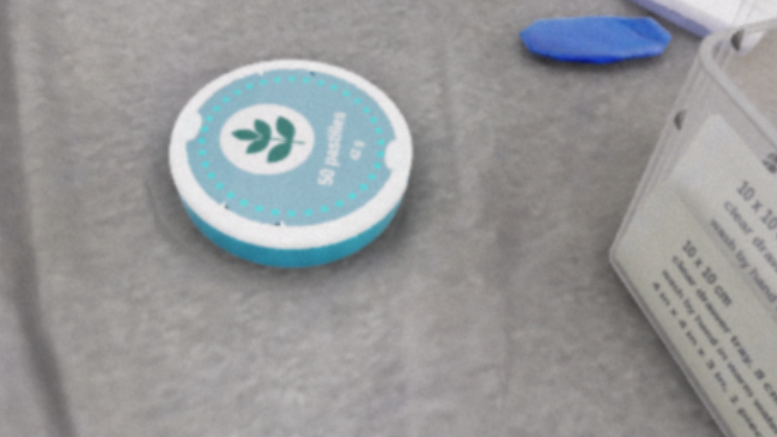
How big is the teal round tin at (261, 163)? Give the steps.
Real span: about 7.5 cm
Edge pixels: (170, 163), (411, 163)
Span in the image = 411 - 170 = 241 px
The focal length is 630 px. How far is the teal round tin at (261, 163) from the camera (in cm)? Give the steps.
Distance = focal length * real span / span in the image = 630 * 7.5 / 241 = 19.6 cm
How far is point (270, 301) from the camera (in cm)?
19.4
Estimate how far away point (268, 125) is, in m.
0.203
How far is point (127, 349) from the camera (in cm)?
18.5
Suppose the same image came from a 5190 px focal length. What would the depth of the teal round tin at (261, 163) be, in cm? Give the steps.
Distance = focal length * real span / span in the image = 5190 * 7.5 / 241 = 161.5 cm
